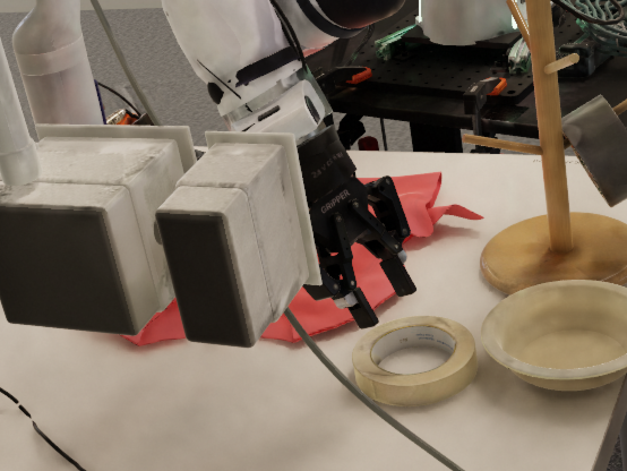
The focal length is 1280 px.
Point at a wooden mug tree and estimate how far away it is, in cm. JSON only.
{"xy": [529, 249], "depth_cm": 133.5}
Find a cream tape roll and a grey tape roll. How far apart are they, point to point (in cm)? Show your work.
Cream tape roll: at (464, 361), depth ≈ 116.7 cm
Grey tape roll: at (613, 164), depth ≈ 123.2 cm
Gap in the image plane ≈ 24.1 cm
Depth gap = 123.2 - 116.7 = 6.5 cm
Straight-line distance = √(gap in the image plane² + depth gap²) = √(24.1² + 6.5²) = 25.0 cm
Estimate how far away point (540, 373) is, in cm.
110.5
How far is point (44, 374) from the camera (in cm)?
133.7
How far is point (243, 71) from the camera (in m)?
1.078
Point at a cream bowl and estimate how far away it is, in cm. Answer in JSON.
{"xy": [539, 343], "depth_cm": 120.8}
